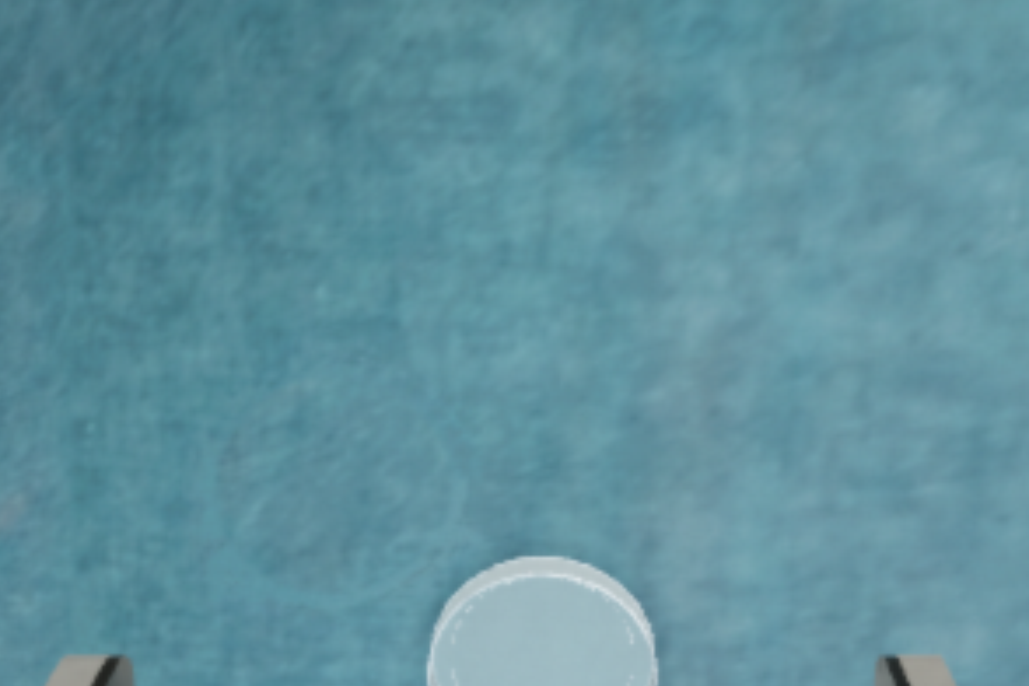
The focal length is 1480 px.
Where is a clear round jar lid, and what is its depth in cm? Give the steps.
Pixel: (568, 659)
Endpoints: (427, 666), (654, 666)
Size in the image = 654 − 427 = 227 px
Actual size ≈ 6.1 cm
Distance from the camera = focal length × actual size ÷ size in the image = 1480 × 6.1 ÷ 227 = 39.8 cm
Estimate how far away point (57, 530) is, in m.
0.388
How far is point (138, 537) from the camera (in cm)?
38.8
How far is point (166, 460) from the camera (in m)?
0.383
